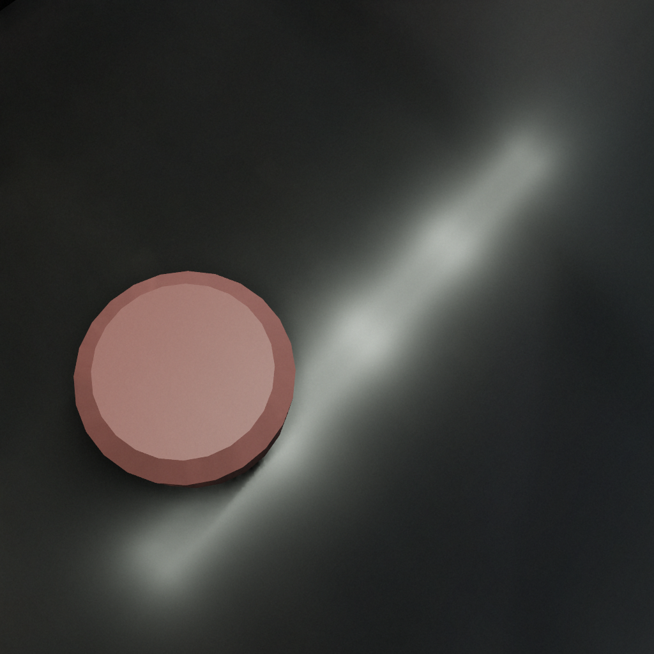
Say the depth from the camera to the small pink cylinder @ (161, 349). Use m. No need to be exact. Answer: Roughly 0.14 metres
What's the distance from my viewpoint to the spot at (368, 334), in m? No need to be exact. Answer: Roughly 0.18 metres
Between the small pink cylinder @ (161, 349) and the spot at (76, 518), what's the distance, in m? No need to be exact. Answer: Roughly 0.06 metres
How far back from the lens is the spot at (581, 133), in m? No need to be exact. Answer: Roughly 0.21 metres
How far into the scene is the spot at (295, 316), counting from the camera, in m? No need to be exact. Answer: Roughly 0.18 metres
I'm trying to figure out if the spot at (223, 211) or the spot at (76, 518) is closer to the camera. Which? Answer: The spot at (76, 518)
